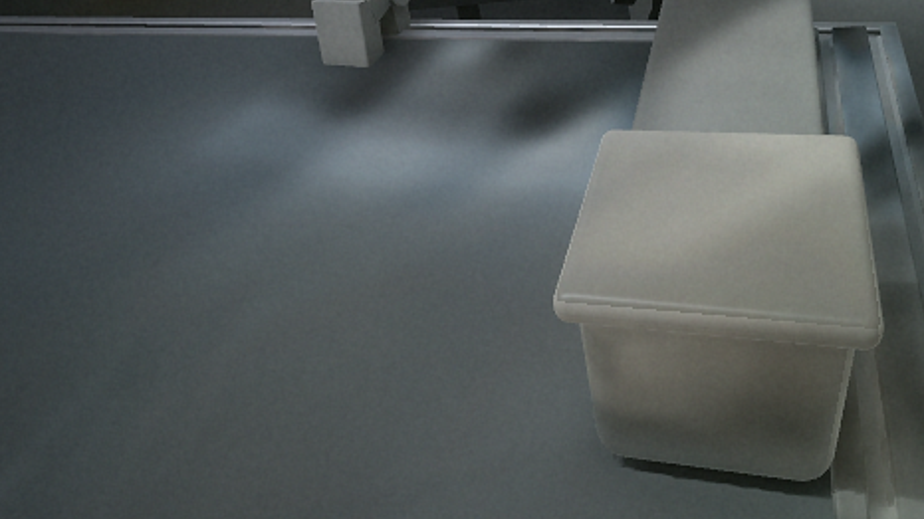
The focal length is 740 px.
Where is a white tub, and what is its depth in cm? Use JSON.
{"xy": [714, 262], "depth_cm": 22.1}
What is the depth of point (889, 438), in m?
0.265
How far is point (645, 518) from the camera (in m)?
0.260
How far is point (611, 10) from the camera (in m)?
1.242
